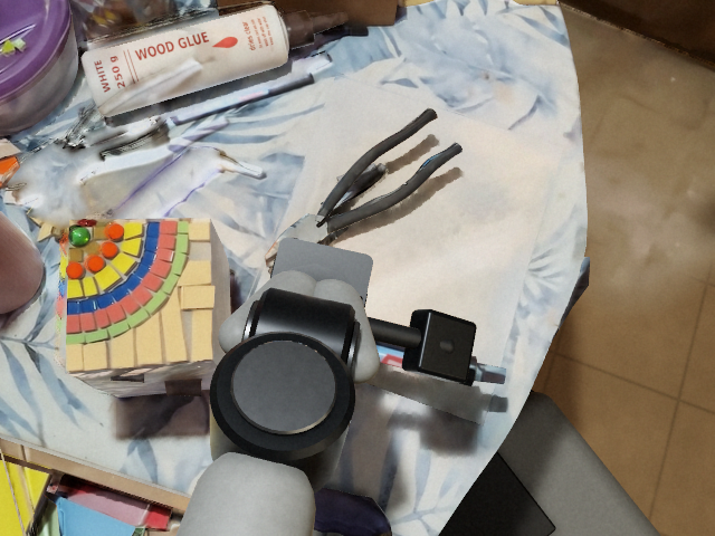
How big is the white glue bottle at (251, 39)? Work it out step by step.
Real size ≈ 25.1 cm
Endpoints: (89, 86), (346, 13)
Size in the image = sqrt((346 - 89)^2 + (86 - 13)^2) = 267 px
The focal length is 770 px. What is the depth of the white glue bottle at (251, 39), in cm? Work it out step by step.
Distance = focal length * real size / size in the image = 770 * 25.1 / 267 = 72.4 cm
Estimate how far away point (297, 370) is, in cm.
33.8
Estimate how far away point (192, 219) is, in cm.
54.3
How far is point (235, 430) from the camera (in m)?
0.321
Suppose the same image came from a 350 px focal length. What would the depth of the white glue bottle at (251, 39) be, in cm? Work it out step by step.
Distance = focal length * real size / size in the image = 350 * 25.1 / 267 = 32.9 cm
